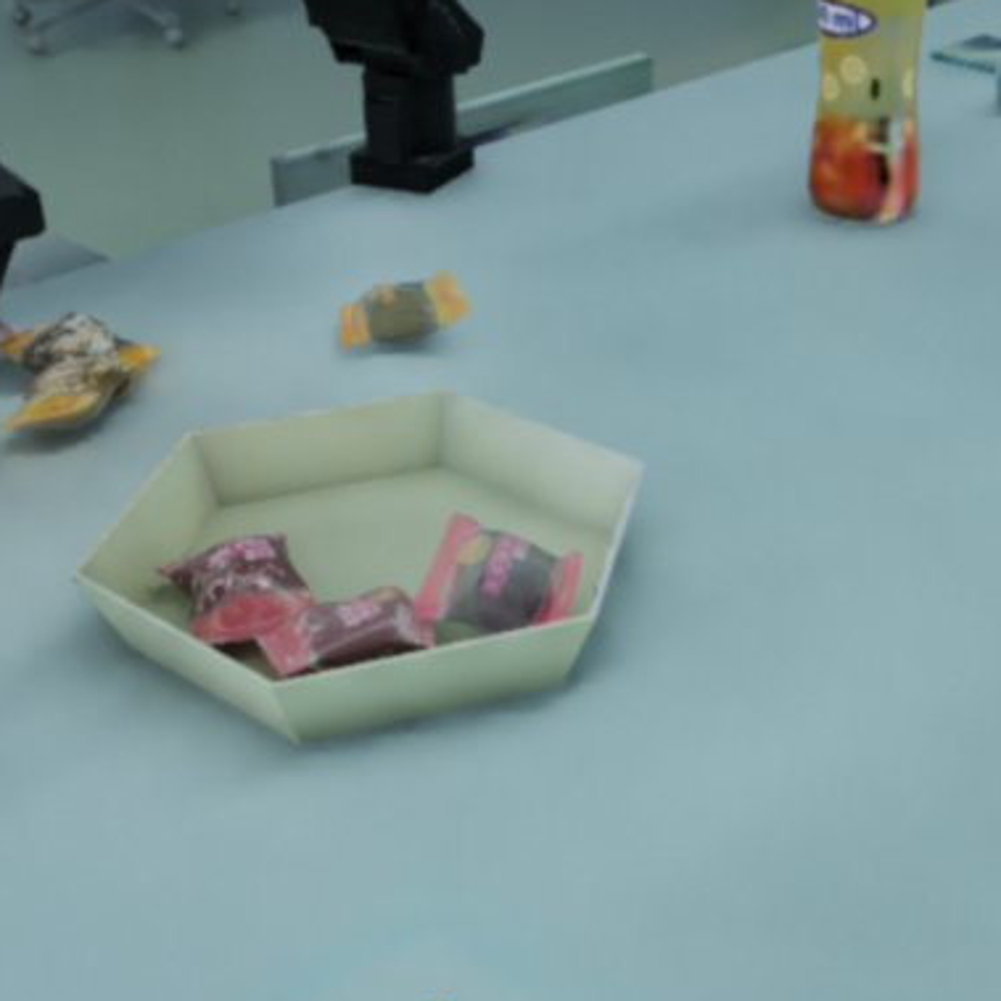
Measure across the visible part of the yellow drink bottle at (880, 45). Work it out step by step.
Actual span ≈ 5.8 cm
Opposite edges: (819, 44), (918, 47)
Span in pixels = √((918 − 819)² + (47 − 44)²) = 99 px
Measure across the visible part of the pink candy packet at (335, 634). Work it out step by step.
Actual span ≈ 5.7 cm
Opposite edges: (264, 652), (417, 614)
Span in pixels = √((417 − 264)² + (652 − 614)²) = 158 px
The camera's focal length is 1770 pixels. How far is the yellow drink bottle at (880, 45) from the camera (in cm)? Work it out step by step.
Depth = focal length × actual span ÷ span in pixels = 1770 × 5.8 ÷ 99 = 103.7 cm
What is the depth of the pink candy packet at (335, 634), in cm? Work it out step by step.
Depth = focal length × actual span ÷ span in pixels = 1770 × 5.7 ÷ 158 = 63.9 cm
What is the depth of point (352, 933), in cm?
53.5
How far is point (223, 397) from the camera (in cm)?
88.0
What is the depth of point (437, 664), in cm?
61.2
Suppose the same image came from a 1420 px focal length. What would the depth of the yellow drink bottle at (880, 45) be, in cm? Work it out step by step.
Depth = focal length × actual span ÷ span in pixels = 1420 × 5.8 ÷ 99 = 83.2 cm
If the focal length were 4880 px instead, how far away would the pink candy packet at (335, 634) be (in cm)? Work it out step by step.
Depth = focal length × actual span ÷ span in pixels = 4880 × 5.7 ÷ 158 = 176.1 cm
